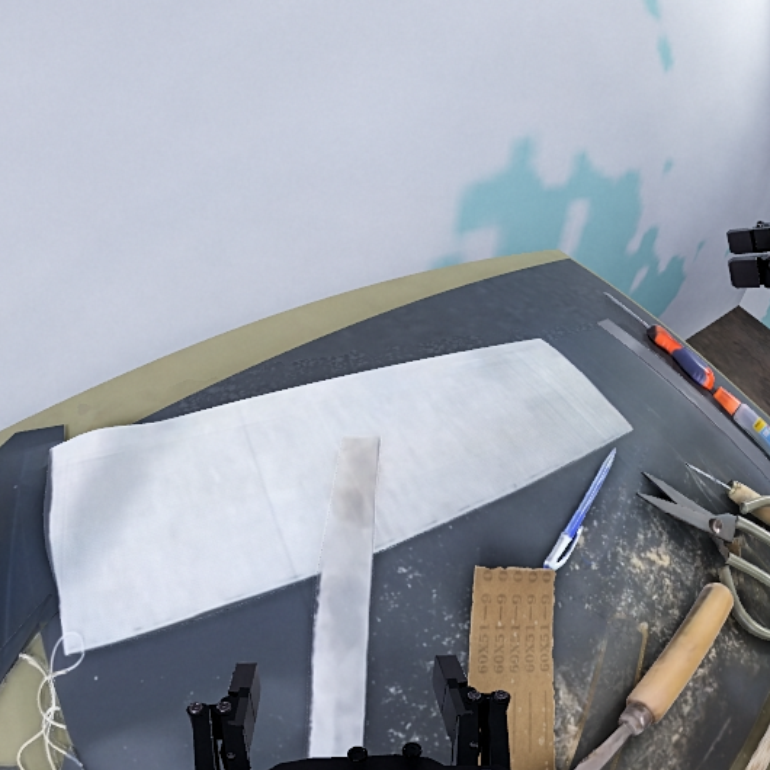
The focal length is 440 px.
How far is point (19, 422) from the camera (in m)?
0.386
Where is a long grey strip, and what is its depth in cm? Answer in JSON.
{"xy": [352, 584], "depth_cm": 27.9}
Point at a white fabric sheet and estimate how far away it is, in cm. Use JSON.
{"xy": [238, 485], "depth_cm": 33.0}
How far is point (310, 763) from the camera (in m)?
0.101
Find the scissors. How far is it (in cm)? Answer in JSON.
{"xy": [677, 509], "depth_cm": 29.1}
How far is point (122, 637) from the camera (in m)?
0.254
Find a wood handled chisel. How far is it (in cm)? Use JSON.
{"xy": [714, 615], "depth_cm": 21.5}
